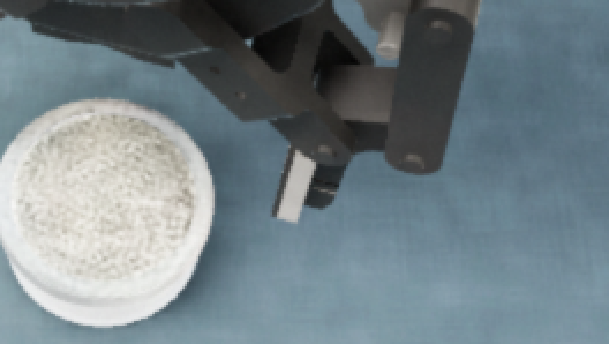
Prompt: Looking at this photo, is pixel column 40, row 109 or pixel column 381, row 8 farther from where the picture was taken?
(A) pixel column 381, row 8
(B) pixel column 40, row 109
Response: B

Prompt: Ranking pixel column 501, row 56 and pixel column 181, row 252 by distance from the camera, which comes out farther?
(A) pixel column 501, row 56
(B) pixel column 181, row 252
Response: A

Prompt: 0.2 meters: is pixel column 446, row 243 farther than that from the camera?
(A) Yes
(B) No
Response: A

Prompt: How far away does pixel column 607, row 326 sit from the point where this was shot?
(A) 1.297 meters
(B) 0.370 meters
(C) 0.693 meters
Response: B

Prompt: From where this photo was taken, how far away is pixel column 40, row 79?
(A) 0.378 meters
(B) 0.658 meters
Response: A

